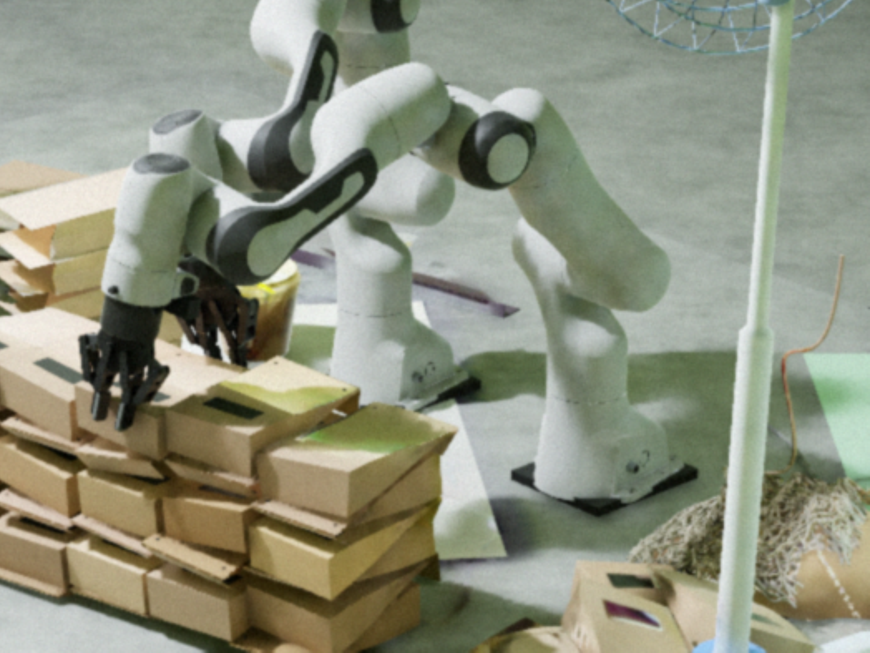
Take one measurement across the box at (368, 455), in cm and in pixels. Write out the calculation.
Actual span ≈ 25.9 cm
Edge pixels: (265, 497), (449, 423)
Span in the image = √((449 - 265)² + (497 - 423)²) = 198 px
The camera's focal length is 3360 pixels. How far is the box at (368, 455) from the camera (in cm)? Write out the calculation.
Distance from the camera = focal length × actual span / span in the image = 3360 × 25.9 / 198 = 439.5 cm
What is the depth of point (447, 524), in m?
4.60
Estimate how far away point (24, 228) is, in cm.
488.8
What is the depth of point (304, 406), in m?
4.21
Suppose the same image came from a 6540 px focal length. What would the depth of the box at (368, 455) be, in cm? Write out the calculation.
Distance from the camera = focal length × actual span / span in the image = 6540 × 25.9 / 198 = 855.5 cm
